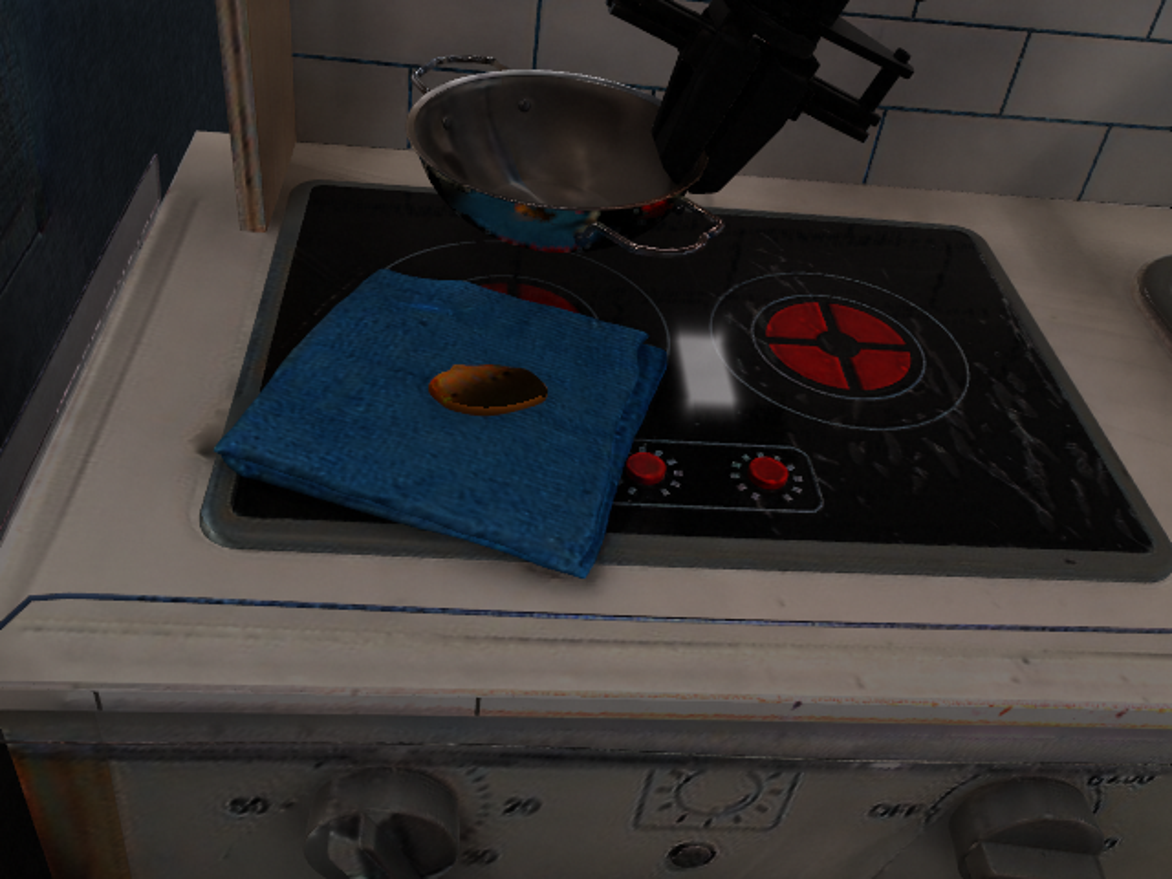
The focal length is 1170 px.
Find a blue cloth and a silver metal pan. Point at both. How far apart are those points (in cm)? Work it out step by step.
Blue cloth: at (359, 361), depth ≈ 36.0 cm
Silver metal pan: at (497, 156), depth ≈ 41.7 cm
Gap in the image plane ≈ 8.6 cm
Depth gap = 41.7 − 36.0 = 5.7 cm
Straight-line distance = √(gap in the image plane² + depth gap²) = √(8.6² + 5.7²) = 10.3 cm
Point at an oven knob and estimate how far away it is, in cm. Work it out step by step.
Pixel: (356, 835)
Edges: (307, 823), (459, 823)
Apparent size = 459 − 307 = 152 px
True size ≈ 4.0 cm
Depth = focal length × true size / apparent size = 1170 × 4.0 / 152 = 30.8 cm
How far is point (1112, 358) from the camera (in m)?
0.43
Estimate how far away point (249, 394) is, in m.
0.35
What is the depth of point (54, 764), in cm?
30.7
